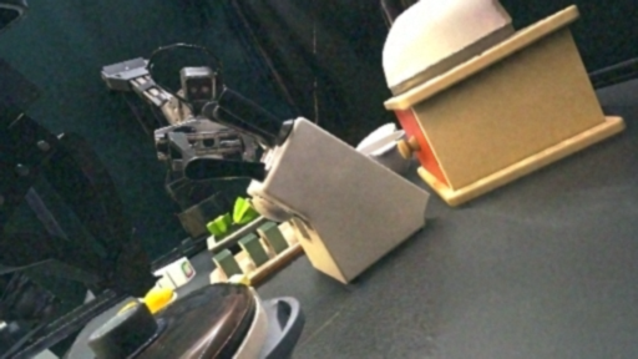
the black handled utensil at <256, 116> depth beyond the surface at <626, 256> (centimeters): 8.1
the wooden box at <489, 135> range from camera (centimeters): 27.9
the knife block at <357, 237> distance from viewpoint (centimeters): 25.3
the black handled utensil at <256, 116> to the wooden box at <489, 135> straight line (centimeters): 20.0
proximity winner the surface at <550, 117> vs the surface at <409, 307>: surface at <409, 307>
Euclidean distance the knife block at <357, 237> to the surface at <550, 117> (centimeters): 19.3
distance the surface at <626, 256> to the surface at <580, 132> (centimeters): 16.0
the surface at <409, 307> to the surface at <305, 357> dist (centimeters): 7.3
